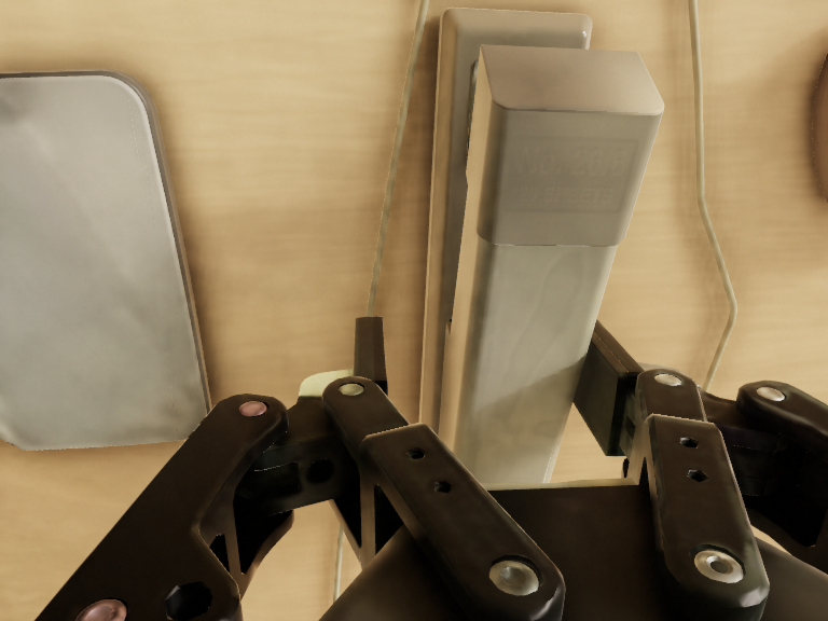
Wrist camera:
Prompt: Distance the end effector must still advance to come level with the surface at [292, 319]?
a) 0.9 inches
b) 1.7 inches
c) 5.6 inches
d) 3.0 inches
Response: a

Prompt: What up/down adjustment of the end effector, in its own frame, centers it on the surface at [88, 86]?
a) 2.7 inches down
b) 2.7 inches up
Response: b

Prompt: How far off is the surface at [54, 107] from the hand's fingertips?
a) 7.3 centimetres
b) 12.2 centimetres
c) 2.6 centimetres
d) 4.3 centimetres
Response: b

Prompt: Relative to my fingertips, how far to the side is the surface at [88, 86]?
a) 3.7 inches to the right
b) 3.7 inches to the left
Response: b

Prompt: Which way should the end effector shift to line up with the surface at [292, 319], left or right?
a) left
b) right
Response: a

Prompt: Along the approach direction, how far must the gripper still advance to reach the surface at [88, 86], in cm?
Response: 1.1 centimetres

